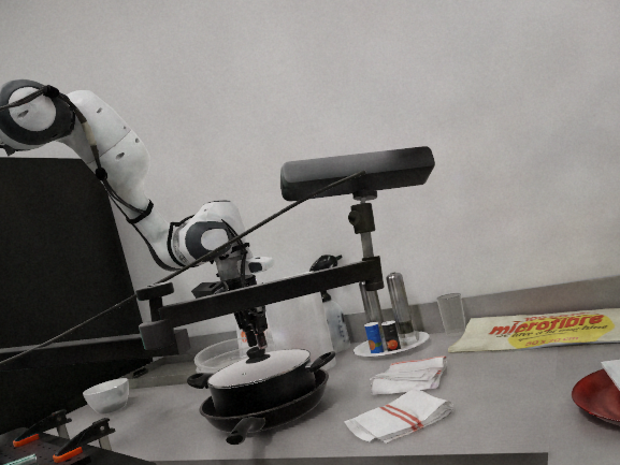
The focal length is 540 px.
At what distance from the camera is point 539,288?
58.56 inches

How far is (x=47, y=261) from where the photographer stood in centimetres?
188.8

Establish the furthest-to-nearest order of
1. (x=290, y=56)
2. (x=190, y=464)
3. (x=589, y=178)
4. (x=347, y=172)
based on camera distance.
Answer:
(x=290, y=56), (x=589, y=178), (x=190, y=464), (x=347, y=172)

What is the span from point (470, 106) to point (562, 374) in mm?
804

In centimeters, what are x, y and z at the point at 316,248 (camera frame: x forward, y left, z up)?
(180.9, -2.5, -6.0)

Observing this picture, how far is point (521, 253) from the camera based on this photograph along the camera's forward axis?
151.8 cm

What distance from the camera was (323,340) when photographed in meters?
1.524

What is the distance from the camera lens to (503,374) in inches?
45.10

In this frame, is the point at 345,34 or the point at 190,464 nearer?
the point at 190,464

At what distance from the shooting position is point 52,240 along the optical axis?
1.922 metres

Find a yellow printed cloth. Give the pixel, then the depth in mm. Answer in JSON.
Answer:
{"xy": [605, 332], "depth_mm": 1204}

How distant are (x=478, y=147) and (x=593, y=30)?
0.395 meters

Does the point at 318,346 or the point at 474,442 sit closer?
the point at 474,442

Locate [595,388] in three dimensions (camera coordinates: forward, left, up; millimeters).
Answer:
(937, -524, -286)

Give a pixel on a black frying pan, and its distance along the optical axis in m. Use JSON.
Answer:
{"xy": [253, 423], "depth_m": 1.039}

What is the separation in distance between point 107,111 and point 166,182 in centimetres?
100.8

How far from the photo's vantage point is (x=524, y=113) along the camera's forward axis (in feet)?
4.851

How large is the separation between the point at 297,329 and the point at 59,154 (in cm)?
135.5

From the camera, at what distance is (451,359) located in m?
1.340
